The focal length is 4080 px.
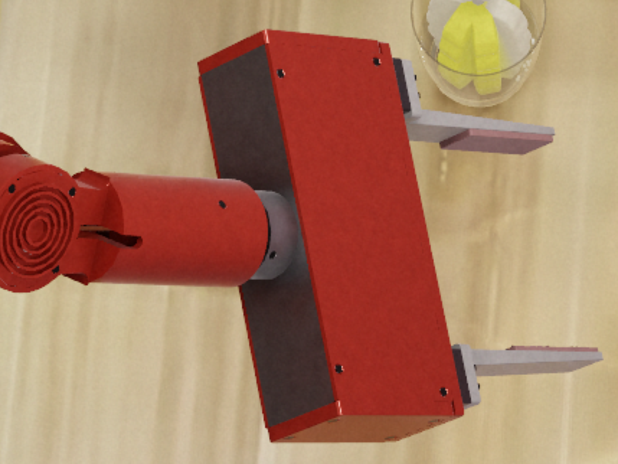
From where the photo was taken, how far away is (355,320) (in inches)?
64.72

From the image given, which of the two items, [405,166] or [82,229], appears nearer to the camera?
[82,229]

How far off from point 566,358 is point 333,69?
0.558 ft

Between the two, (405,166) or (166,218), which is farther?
(405,166)

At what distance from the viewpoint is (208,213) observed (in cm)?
160.2

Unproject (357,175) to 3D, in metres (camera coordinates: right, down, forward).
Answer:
(0.020, -0.023, 1.672)

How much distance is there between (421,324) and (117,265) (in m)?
0.156

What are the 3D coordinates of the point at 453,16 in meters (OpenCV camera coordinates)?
(0.078, -0.116, 2.198)

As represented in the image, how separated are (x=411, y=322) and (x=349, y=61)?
0.369ft

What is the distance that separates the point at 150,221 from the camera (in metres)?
1.579

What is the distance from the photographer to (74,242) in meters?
1.571

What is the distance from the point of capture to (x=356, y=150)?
1676 mm

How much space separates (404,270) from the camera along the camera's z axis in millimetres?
1674

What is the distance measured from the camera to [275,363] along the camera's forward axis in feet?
5.407

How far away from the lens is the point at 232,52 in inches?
65.83
